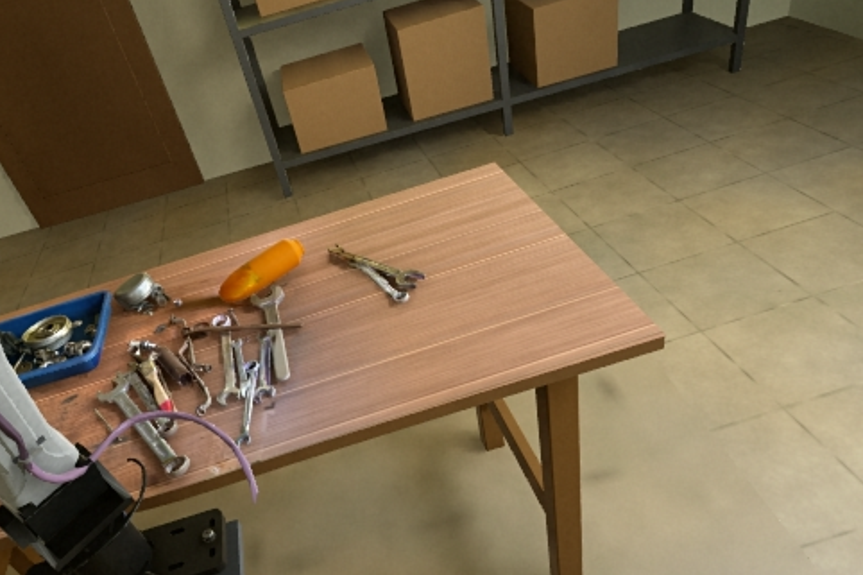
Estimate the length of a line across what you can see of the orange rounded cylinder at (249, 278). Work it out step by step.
True size ≈ 15.0 cm
Endpoints: (220, 298), (300, 245)
Apparent size = √((300 − 220)² + (298 − 245)²) = 96 px
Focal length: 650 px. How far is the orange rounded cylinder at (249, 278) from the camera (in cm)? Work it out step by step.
Distance = focal length × true size ÷ apparent size = 650 × 15.0 ÷ 96 = 101.6 cm
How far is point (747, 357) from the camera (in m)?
1.53
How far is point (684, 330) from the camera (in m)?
1.65
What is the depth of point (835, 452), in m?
1.29
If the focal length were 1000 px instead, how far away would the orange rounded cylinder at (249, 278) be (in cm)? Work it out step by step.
Distance = focal length × true size ÷ apparent size = 1000 × 15.0 ÷ 96 = 156.2 cm
